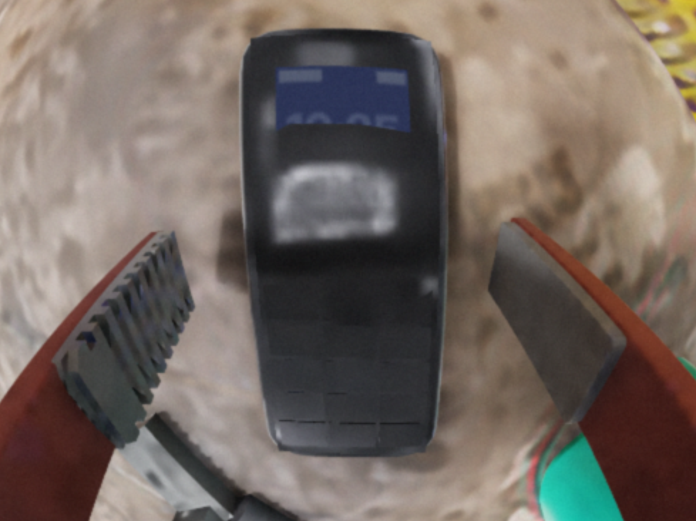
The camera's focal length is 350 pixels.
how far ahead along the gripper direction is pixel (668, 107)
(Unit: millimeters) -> That'd be 34 millimeters.
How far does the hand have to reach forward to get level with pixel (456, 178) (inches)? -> 0.8 inches forward.
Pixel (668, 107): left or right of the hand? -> Easy: right.
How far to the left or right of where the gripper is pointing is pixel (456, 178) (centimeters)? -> Something like 3.1 centimeters to the right.
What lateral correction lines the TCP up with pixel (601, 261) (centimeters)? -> Estimate: 8.3 centimeters to the right.
